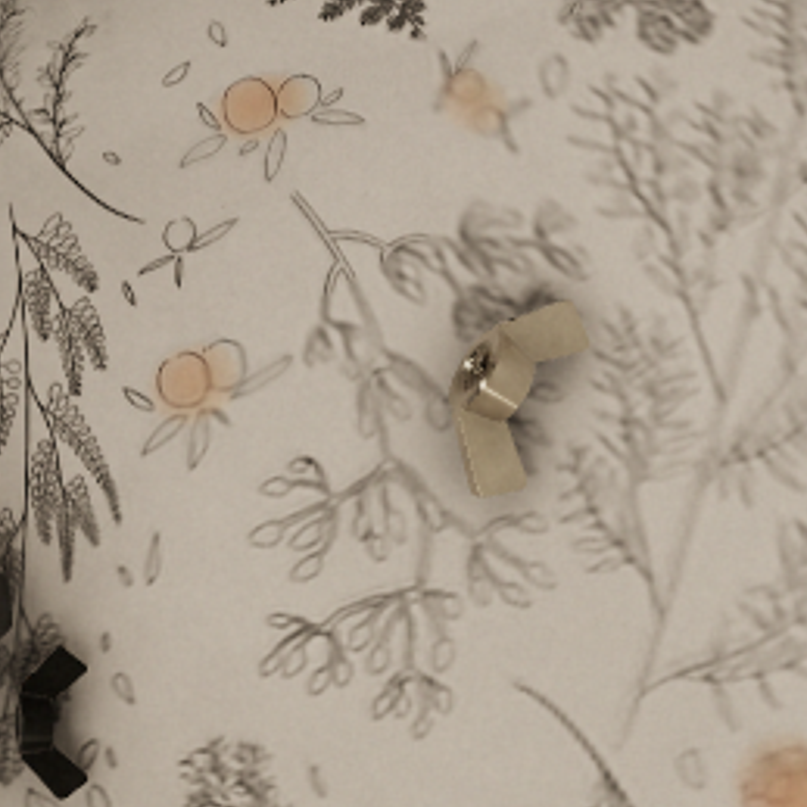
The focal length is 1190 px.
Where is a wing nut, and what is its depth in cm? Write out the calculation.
Position in the image: (481, 391)
Opposite edges: (467, 479), (546, 305)
Size in pixels = sqrt((546 - 467)**2 + (479 - 305)**2) = 191 px
Actual size ~ 3.4 cm
Distance = focal length * actual size / size in pixels = 1190 * 3.4 / 191 = 21.2 cm
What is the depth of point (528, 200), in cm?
22.0
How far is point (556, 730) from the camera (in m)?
0.201
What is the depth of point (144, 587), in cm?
21.2
